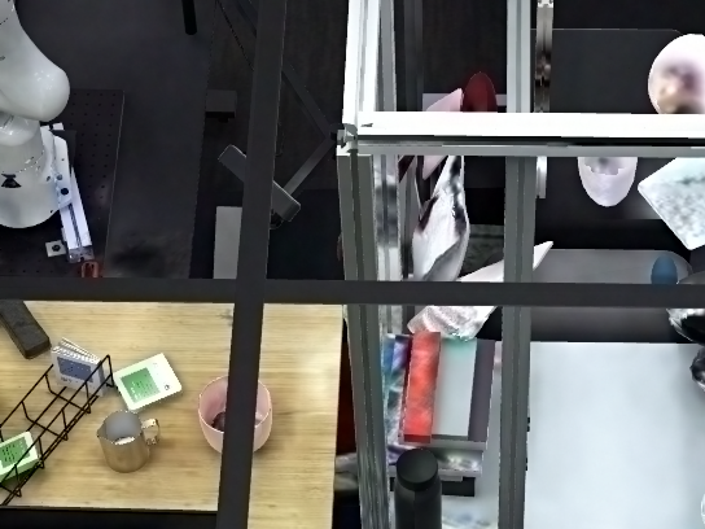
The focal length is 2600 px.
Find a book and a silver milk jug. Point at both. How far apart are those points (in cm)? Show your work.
Book: at (423, 374), depth ≈ 440.0 cm
Silver milk jug: at (126, 446), depth ≈ 438.4 cm
Difference in the image plane ≈ 51.6 cm
Depth difference = 440.0 − 438.4 = 1.6 cm
Distance = √(difference in the image plane² + depth difference²) = √(51.6² + 1.6²) = 51.6 cm
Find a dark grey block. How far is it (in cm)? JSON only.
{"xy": [9, 318], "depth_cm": 459.9}
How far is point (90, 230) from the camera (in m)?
4.79
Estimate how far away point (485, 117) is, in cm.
332.2
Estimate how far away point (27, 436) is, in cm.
445.1
